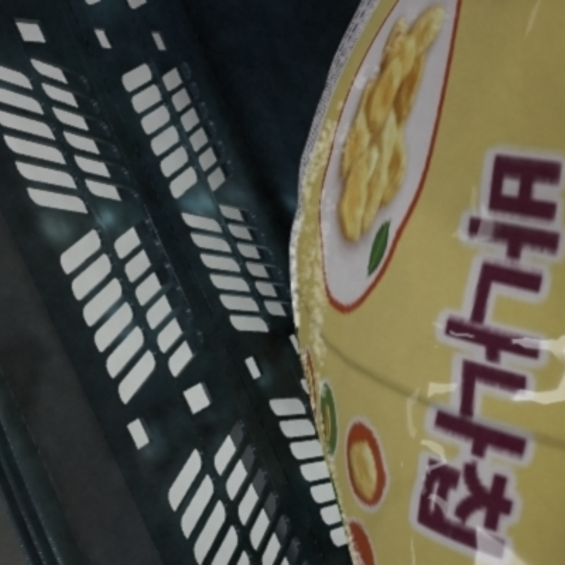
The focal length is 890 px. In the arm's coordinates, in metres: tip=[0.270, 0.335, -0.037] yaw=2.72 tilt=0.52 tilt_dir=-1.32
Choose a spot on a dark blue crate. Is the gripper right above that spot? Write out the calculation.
Dark blue crate: pixel (28, 352)
Where the gripper would land: (471, 350)
Error right in the image ≈ -0.123 m
Error up in the image ≈ -0.028 m
Image right, in the arm's axes = (cos(yaw), sin(yaw)) = (cos(2.72), sin(2.72)) = (-0.912, 0.409)
Image up, in the arm's axes = (-sin(yaw), cos(yaw)) = (-0.409, -0.912)
Move = error right × image right + error up × image up = -0.123 × (-0.912, 0.409) + (-0.028) × (-0.409, -0.912) = (0.124, -0.025) m
Goal = tip + move = (0.270, 0.335) + (0.124, -0.025) = (0.394, 0.310) m
Length of the move = √(0.124² + (-0.025)²) = 0.126 m
Lined up (within 0.02 m)? 0.126 ≥ 0.02, so no
